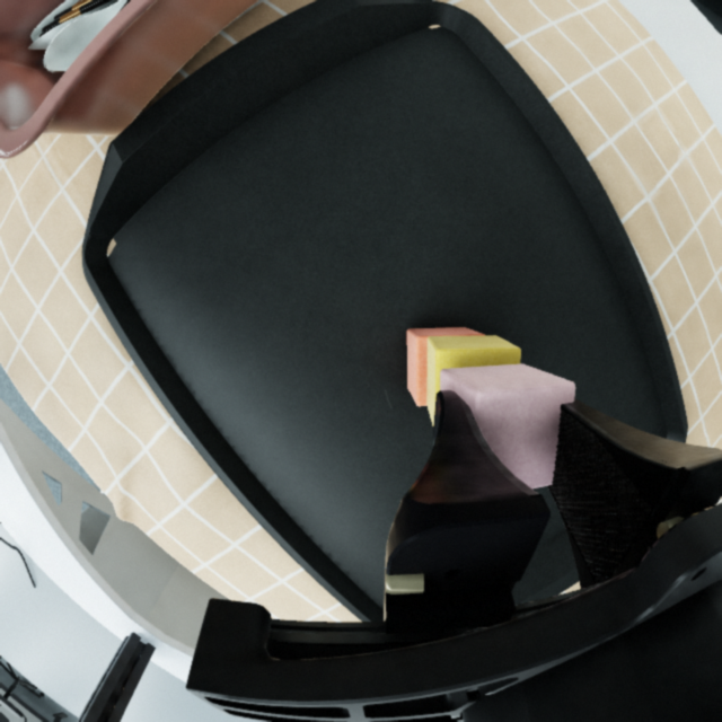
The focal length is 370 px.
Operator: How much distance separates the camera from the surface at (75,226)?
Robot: 0.190 m
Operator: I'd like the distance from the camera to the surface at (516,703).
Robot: 0.031 m
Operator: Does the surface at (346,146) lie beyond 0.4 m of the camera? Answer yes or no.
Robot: No
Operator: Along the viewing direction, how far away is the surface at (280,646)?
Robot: 0.051 m
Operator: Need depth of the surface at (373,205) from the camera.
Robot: 0.191 m
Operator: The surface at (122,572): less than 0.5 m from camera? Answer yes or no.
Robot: Yes
